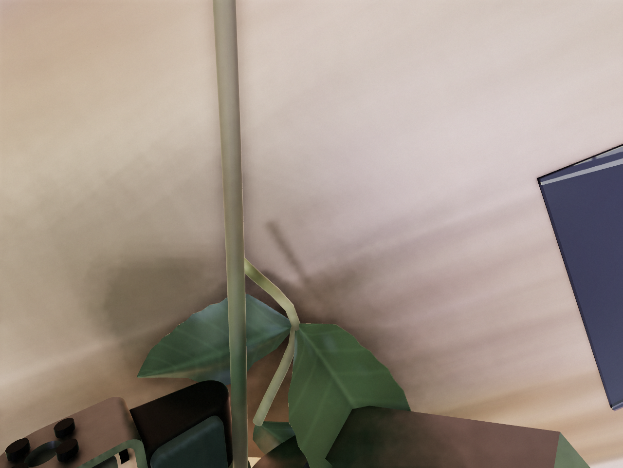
Estimate the camera's range to the spot at pixel (x=215, y=270). Answer in millimetres. Number only.

102

Tell me how far into the scene the spot at pixel (x=589, y=424) sits, measured from the camera. Answer in millimetres. Number only.

127

In the actual world, the spot at pixel (x=589, y=424) is how far from the spot at pixel (x=57, y=332)? Answer in millimetres. Number only.

221

Which is the closer of the two, the spot at pixel (x=57, y=332) or the spot at pixel (x=149, y=135)?

spot at pixel (x=149, y=135)

How far off is the spot at pixel (x=237, y=62) from whoever took this picture? Answer in millimetres. Number only.

63

Checking: how far is the spot at pixel (x=513, y=10) from my camera right now? Answer in millimetres. Number only.

74

What's the 3D distance the spot at pixel (x=605, y=36) to the spot at pixel (x=149, y=135)? Answer in millimetres. Number only.

125

